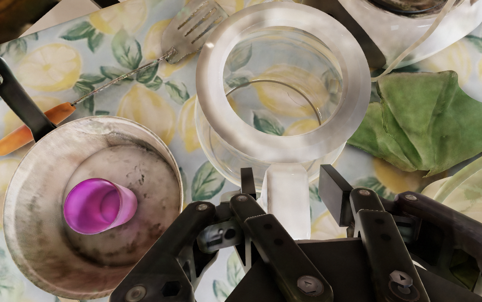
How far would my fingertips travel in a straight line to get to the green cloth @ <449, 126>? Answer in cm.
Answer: 21.6 centimeters
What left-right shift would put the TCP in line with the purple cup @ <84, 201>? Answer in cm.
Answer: left 18.3 centimeters
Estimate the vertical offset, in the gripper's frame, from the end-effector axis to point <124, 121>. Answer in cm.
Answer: up 1.7 centimeters
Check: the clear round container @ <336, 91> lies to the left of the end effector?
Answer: no
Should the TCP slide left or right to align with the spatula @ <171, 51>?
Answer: left
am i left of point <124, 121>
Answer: no
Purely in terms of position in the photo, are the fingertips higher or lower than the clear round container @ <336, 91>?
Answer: lower
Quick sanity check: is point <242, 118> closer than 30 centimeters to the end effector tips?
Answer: yes
